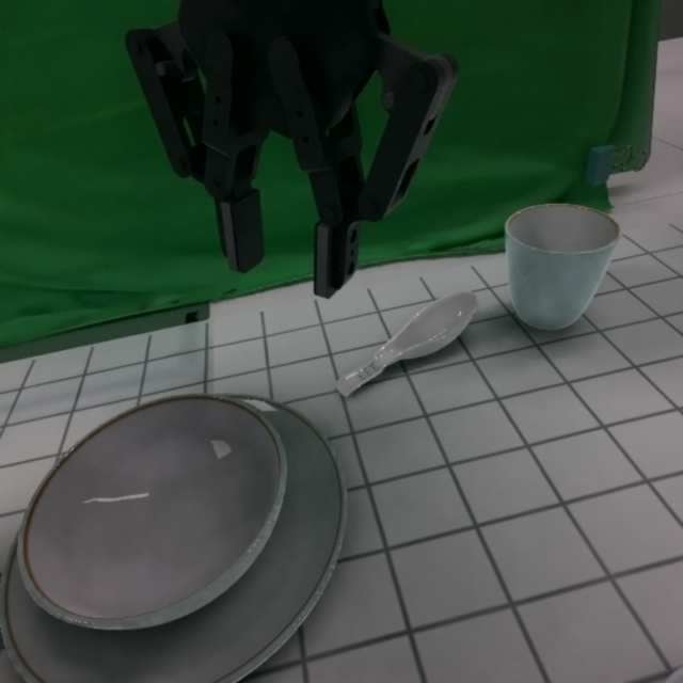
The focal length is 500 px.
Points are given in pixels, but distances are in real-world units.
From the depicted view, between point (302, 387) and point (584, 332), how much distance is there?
20.6 centimetres

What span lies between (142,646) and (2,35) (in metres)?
0.401

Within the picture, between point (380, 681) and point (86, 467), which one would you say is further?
point (86, 467)

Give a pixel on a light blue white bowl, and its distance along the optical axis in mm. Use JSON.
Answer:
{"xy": [98, 554], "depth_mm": 247}

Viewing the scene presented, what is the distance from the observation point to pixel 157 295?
17.90 inches

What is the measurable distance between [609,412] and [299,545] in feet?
0.653

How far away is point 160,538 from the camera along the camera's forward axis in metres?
0.257

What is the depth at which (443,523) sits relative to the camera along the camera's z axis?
0.848ft

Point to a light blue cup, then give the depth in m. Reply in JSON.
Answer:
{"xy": [557, 256], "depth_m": 0.309}

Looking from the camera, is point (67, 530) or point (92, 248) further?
point (92, 248)

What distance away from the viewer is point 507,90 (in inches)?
16.51

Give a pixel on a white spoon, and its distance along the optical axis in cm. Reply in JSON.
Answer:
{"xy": [445, 311], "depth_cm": 37.0}

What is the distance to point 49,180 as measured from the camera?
0.405m

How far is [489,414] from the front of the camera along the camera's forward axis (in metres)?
0.311

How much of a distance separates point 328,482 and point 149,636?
0.350 ft

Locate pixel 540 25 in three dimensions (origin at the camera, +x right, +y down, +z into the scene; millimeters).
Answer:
(157, -250, 394)

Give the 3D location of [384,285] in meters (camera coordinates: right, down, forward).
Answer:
(0.038, -0.049, 0.436)

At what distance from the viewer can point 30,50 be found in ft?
1.174

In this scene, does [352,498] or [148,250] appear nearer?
[352,498]

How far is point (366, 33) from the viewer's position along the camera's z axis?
6.49 inches
